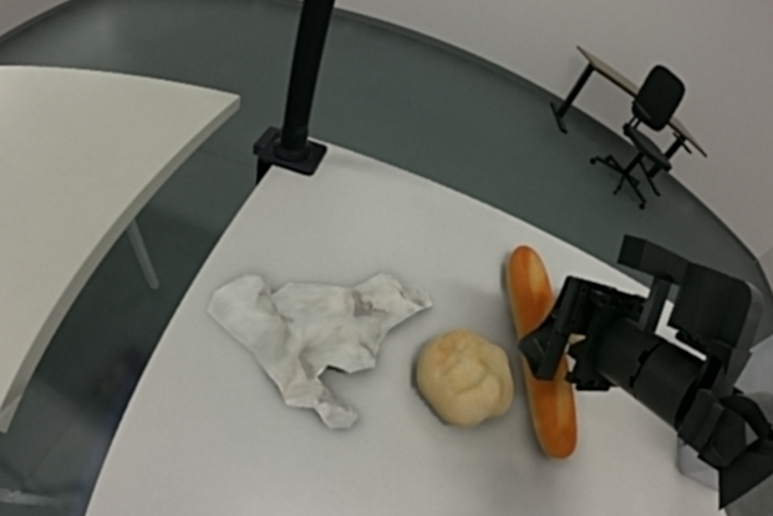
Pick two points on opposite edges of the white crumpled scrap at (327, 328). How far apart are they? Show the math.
Real size: about 15.1 cm
Opposite edges: (244, 274), (374, 360)
Apparent size = sqrt((374 - 244)^2 + (360 - 274)^2) = 156 px
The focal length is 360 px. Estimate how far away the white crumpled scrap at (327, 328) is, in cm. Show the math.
Depth = focal length * real size / apparent size = 360 * 15.1 / 156 = 34.8 cm
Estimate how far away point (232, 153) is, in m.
1.511
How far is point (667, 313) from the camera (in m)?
0.554
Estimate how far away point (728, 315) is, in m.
0.162
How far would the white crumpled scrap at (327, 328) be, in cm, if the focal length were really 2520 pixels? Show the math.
Depth = focal length * real size / apparent size = 2520 * 15.1 / 156 = 243.9 cm
